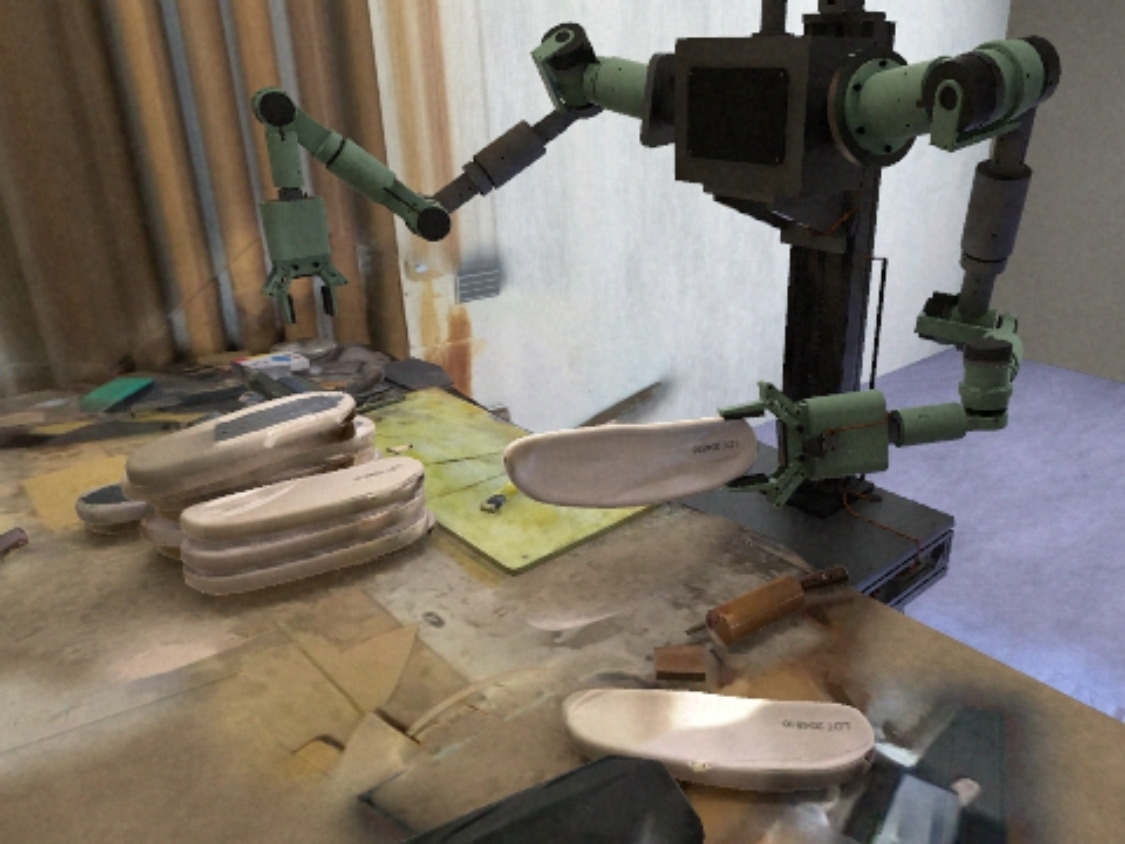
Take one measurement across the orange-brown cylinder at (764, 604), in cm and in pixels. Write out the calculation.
Real span ~ 11.3 cm
Edges: (709, 632), (801, 586)
Span in pixels = sqrt((801 - 709)**2 + (632 - 586)**2) = 103 px
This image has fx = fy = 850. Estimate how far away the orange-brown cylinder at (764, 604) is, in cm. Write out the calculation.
Depth = focal length * real span / span in pixels = 850 * 11.3 / 103 = 93.3 cm
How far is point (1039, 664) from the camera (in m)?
1.88
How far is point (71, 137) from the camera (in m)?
1.48
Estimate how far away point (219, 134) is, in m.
1.64
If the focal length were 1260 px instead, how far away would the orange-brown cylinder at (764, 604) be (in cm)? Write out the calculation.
Depth = focal length * real span / span in pixels = 1260 * 11.3 / 103 = 138.2 cm
